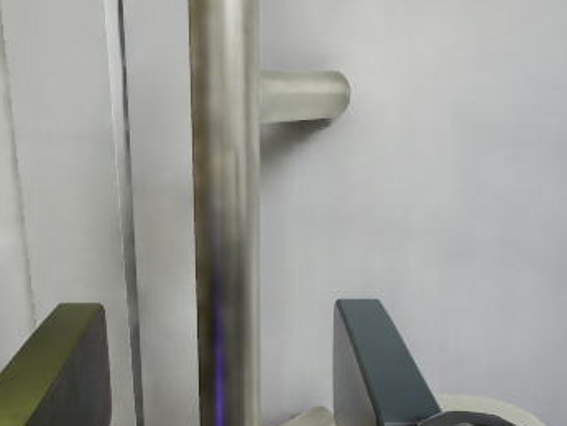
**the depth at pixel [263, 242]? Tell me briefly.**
Roughly 14.7cm from the viewpoint.

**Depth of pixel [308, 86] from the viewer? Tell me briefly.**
About 11.5cm from the camera.

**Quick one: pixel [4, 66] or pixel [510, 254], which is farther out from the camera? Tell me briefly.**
Probably pixel [4, 66].

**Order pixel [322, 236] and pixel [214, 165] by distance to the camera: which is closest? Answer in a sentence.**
Pixel [214, 165] is nearer.

